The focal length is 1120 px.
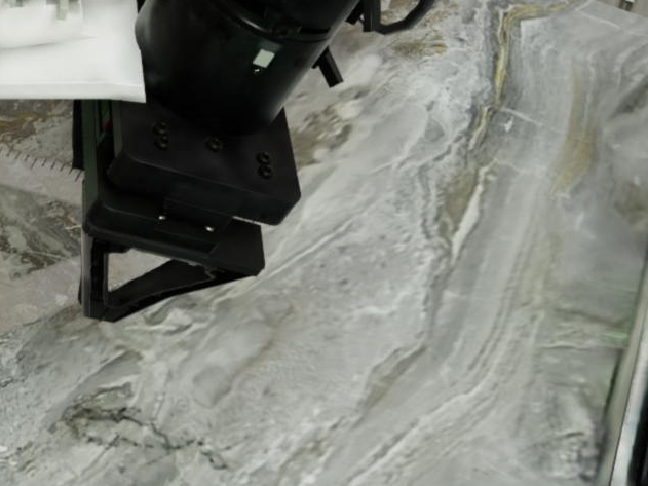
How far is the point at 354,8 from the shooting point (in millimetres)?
364

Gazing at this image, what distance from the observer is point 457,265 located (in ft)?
1.829

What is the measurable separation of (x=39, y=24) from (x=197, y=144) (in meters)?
0.063

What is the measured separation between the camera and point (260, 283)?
1.757 ft

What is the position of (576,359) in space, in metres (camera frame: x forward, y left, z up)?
(0.534, -0.119, -0.055)

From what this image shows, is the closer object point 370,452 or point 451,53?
point 370,452

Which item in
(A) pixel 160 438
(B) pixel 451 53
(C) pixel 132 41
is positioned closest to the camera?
(C) pixel 132 41

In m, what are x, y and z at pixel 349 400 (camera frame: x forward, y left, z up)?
(0.502, -0.011, -0.070)

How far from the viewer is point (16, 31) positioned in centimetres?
35.9

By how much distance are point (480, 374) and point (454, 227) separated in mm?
86

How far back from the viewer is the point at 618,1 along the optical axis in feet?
2.381

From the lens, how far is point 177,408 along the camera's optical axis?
0.489 meters

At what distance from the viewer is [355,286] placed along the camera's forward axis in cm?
54.2

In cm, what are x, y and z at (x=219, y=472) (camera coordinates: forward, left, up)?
(47.3, 4.4, -9.7)

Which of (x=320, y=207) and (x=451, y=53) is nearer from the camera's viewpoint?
(x=320, y=207)

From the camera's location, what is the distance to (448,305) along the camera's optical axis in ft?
1.777

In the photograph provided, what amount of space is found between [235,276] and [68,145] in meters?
0.214

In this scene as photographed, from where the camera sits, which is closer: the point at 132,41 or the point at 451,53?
the point at 132,41

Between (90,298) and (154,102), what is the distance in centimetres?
9.1

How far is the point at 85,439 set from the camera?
47.5 cm

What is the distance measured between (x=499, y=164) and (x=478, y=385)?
5.50 inches

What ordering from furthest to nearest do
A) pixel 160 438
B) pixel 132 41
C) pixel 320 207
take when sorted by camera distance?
pixel 320 207
pixel 160 438
pixel 132 41

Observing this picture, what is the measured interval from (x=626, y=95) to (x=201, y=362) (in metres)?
0.305
